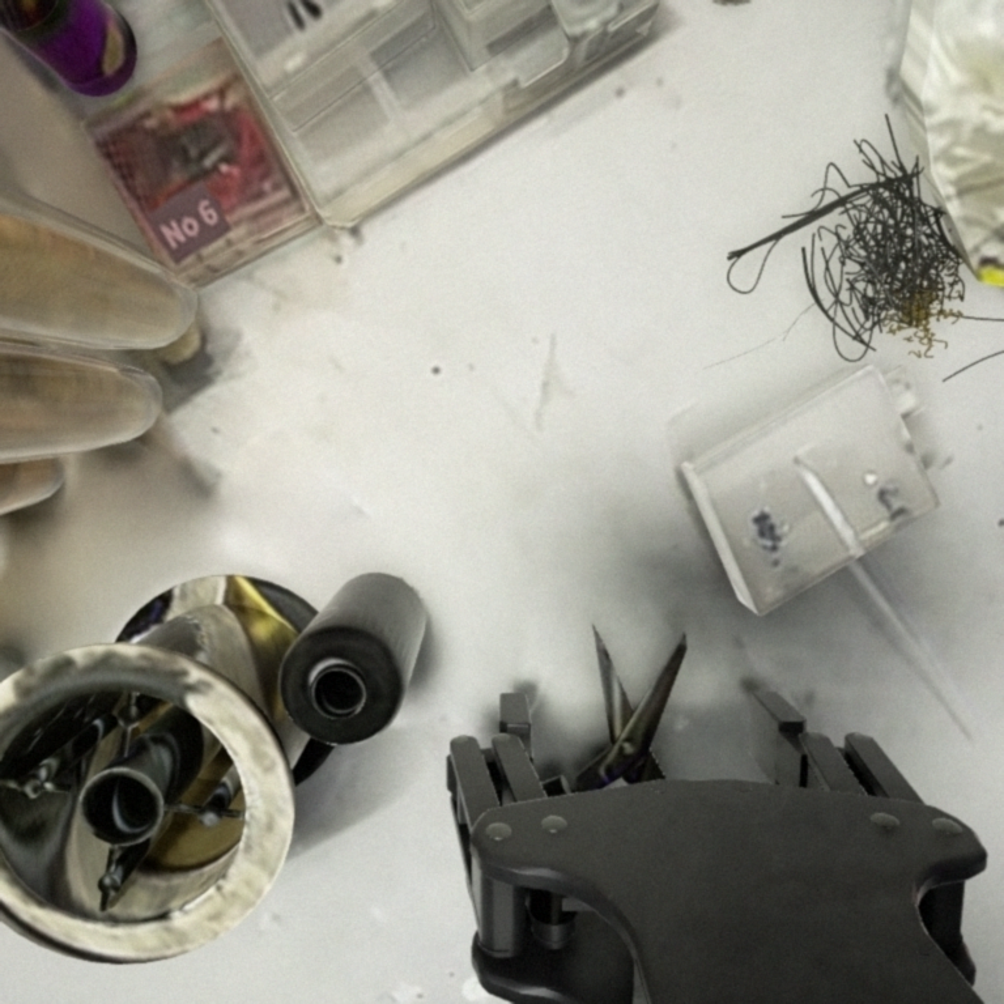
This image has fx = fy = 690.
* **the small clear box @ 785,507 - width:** 6.0 centimeters
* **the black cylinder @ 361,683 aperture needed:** 2.9 centimeters
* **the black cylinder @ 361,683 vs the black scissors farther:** The black scissors
